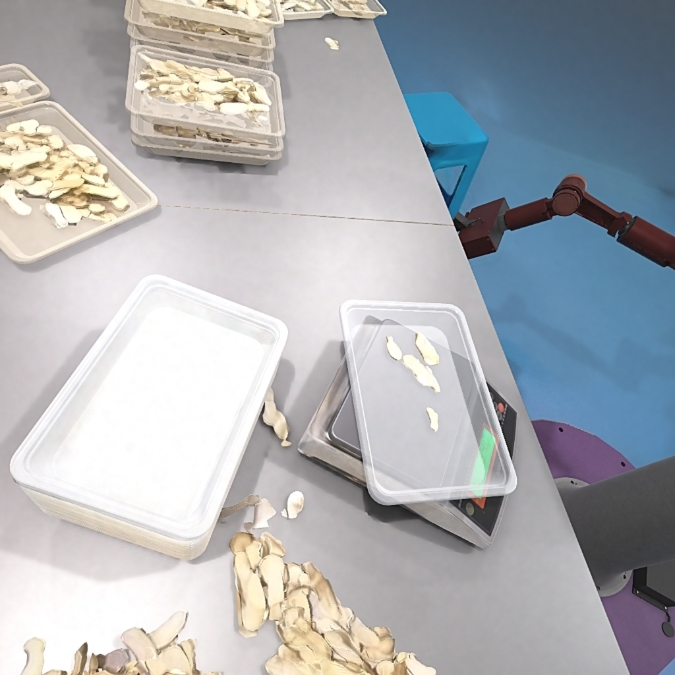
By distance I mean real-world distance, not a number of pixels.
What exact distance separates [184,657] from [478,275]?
1754 millimetres

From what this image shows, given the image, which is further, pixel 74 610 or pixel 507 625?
pixel 507 625

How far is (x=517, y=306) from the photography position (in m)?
1.901

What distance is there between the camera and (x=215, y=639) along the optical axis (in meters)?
0.454

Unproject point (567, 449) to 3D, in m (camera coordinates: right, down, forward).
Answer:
(0.579, 0.283, 1.206)

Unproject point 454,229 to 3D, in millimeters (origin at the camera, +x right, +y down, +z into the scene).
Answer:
(212, -195, 868)

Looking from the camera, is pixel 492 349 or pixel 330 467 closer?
pixel 330 467

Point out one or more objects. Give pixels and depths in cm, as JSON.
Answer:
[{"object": "mushroom slice", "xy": [429, 357], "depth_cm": 57.8}, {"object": "filled clear tray", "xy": [155, 96], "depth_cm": 72.3}, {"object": "white plastic container", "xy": [170, 385], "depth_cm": 47.1}]

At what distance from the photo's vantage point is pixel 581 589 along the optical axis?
1.869 ft

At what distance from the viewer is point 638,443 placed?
5.526 feet

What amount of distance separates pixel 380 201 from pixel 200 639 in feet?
2.289

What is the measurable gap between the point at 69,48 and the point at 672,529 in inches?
53.20

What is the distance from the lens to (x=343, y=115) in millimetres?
971

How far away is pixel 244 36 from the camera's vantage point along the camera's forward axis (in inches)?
32.91

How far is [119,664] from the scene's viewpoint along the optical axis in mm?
422

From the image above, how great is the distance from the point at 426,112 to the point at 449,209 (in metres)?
0.366

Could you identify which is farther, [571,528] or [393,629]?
[571,528]

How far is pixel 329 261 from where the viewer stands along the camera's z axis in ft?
2.456
